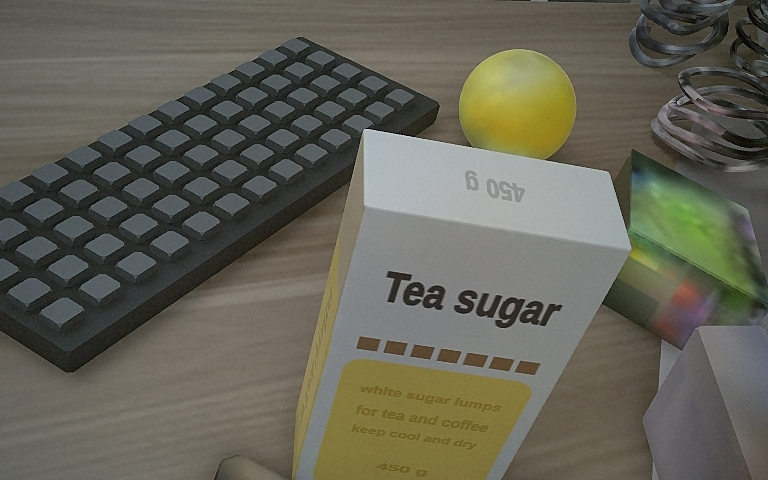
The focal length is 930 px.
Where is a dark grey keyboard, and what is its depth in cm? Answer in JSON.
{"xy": [173, 230], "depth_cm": 47.4}
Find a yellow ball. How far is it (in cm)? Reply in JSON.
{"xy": [522, 112], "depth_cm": 54.6}
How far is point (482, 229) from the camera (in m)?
0.290
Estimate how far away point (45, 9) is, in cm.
61.5
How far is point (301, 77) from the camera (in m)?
0.582
